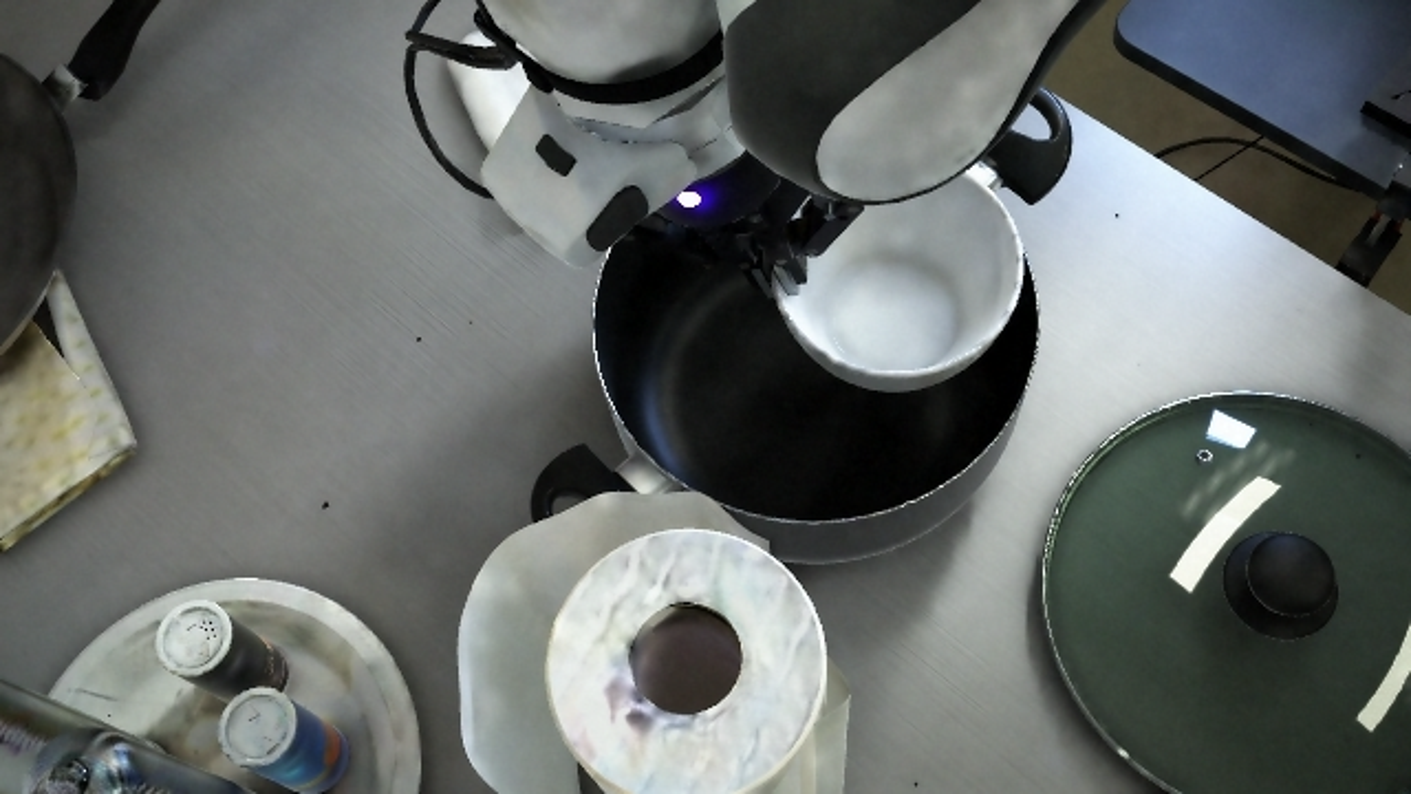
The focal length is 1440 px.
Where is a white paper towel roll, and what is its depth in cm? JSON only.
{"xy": [699, 664], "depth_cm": 63.0}
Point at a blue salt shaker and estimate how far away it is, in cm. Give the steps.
Position in the image: (314, 766)
Endpoints: (265, 778), (301, 705)
Size in pixels = √((301 − 265)² + (778 − 705)²) = 81 px
Physical size ≈ 4.2 cm
Depth = focal length × physical size / size in pixels = 1440 × 4.2 / 81 = 74.7 cm
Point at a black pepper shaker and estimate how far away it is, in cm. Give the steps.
Position in the image: (225, 649)
Endpoints: (200, 688), (243, 624)
Size in pixels = √((243 − 200)² + (688 − 624)²) = 77 px
Physical size ≈ 3.9 cm
Depth = focal length × physical size / size in pixels = 1440 × 3.9 / 77 = 72.9 cm
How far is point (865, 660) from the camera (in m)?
0.810
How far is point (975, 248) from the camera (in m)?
0.787
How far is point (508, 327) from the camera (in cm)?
91.3
